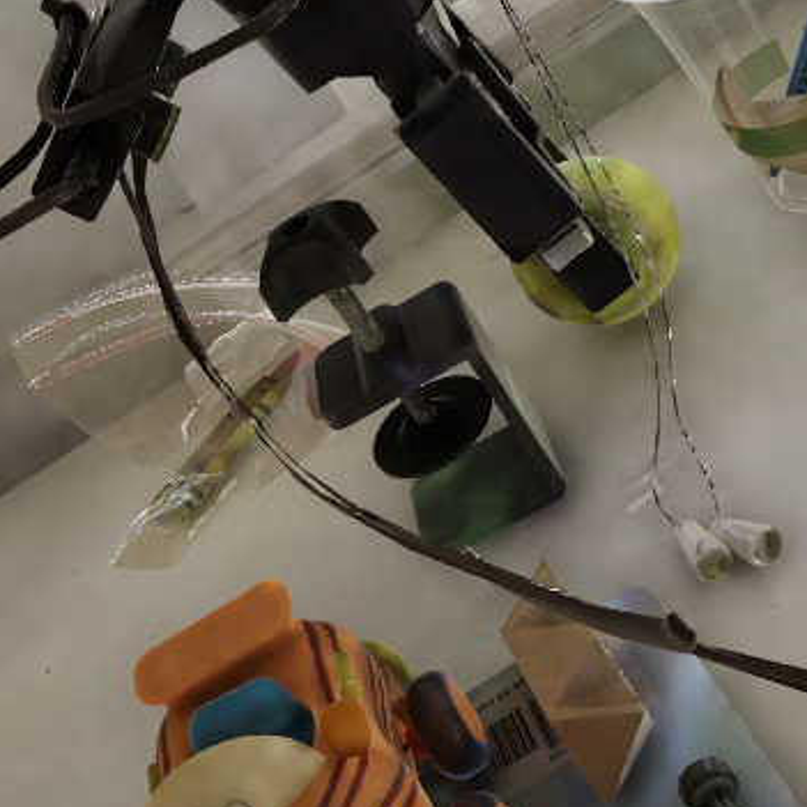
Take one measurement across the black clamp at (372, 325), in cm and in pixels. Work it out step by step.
Physical size ≈ 12.5 cm
Endpoints: (299, 213), (503, 528)
Size in pixels = √((503 - 299)² + (528 - 213)²) = 375 px
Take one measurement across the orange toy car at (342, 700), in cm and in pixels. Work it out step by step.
Physical size ≈ 8.5 cm
Endpoints: (138, 700), (469, 700)
Size in pixels = 469 - 138 = 331 px
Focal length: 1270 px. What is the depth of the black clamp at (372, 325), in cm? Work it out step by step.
Depth = focal length · physical size / size in pixels = 1270 · 12.5 / 375 = 42.3 cm
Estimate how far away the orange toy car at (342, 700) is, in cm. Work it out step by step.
Depth = focal length · physical size / size in pixels = 1270 · 8.5 / 331 = 32.6 cm
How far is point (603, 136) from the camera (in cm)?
59.9
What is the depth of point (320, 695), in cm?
31.3
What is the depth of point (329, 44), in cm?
39.5
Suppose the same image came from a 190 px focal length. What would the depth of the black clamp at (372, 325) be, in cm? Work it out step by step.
Depth = focal length · physical size / size in pixels = 190 · 12.5 / 375 = 6.3 cm
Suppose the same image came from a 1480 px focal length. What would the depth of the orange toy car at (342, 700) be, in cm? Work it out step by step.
Depth = focal length · physical size / size in pixels = 1480 · 8.5 / 331 = 38.0 cm
